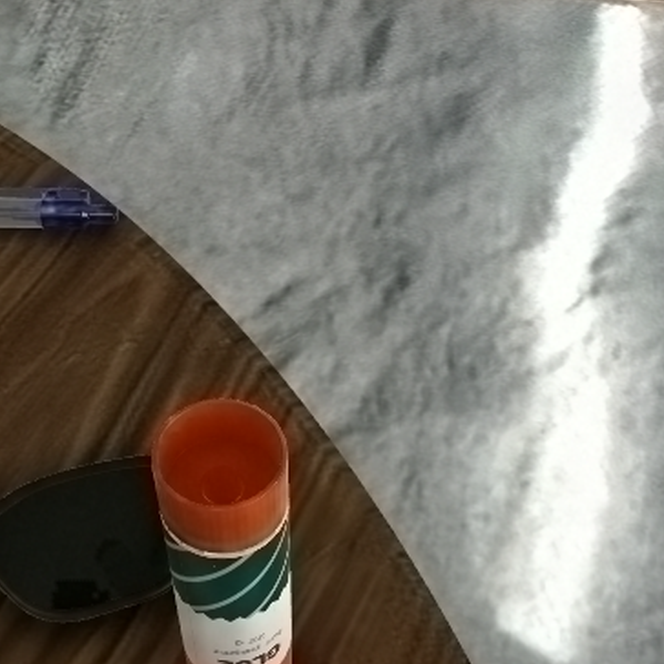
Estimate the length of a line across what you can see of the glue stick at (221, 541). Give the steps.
Real size ≈ 2.6 cm
Edge pixels: (166, 543), (290, 539)
Size in pixels = √((290 − 166)² + (543 − 539)²) = 124 px
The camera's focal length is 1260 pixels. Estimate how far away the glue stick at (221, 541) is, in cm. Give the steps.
Distance from the camera = focal length × real size ÷ size in pixels = 1260 × 2.6 ÷ 124 = 26.4 cm
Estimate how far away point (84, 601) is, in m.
0.331
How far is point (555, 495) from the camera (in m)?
0.926
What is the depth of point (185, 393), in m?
0.382
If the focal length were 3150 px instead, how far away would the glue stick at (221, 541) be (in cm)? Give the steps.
Distance from the camera = focal length × real size ÷ size in pixels = 3150 × 2.6 ÷ 124 = 66.0 cm
